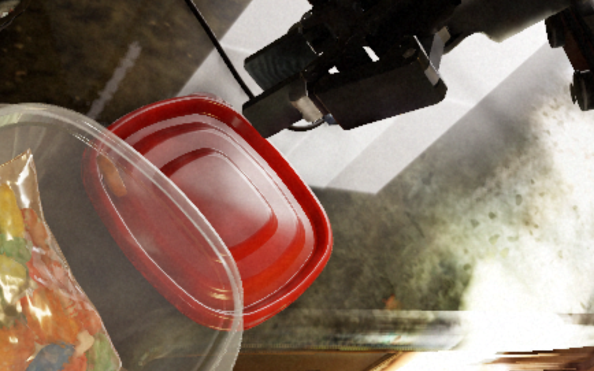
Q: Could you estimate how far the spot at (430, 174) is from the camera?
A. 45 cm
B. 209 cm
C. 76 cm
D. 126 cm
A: C. 76 cm
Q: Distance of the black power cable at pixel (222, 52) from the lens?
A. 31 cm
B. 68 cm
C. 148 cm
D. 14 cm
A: B. 68 cm
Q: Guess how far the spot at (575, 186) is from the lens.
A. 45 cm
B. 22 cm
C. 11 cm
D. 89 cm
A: D. 89 cm
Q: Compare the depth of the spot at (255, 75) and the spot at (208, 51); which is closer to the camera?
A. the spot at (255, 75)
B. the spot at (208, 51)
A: A. the spot at (255, 75)
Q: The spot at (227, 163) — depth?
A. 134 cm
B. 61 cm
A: B. 61 cm
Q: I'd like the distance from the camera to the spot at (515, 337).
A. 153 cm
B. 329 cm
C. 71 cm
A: C. 71 cm
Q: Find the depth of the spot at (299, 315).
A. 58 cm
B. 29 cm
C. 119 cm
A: A. 58 cm
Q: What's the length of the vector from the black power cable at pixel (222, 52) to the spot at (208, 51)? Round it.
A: 1 cm
